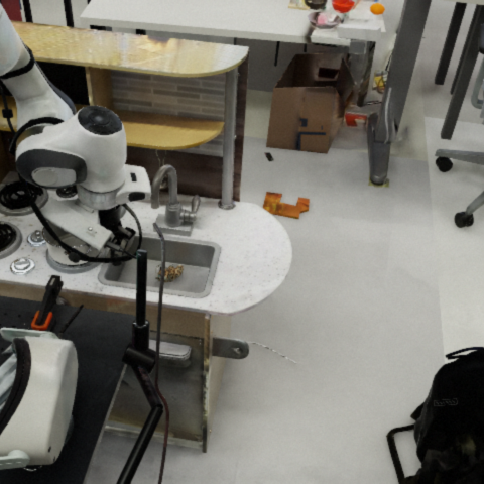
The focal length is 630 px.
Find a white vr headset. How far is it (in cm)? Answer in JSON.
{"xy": [37, 373], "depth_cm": 84.9}
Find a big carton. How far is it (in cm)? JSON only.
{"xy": [317, 93], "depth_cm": 263.5}
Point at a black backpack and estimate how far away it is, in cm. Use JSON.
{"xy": [459, 464], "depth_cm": 141.5}
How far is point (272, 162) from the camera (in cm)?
276.3
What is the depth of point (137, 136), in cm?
138.8
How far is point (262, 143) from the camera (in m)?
2.872
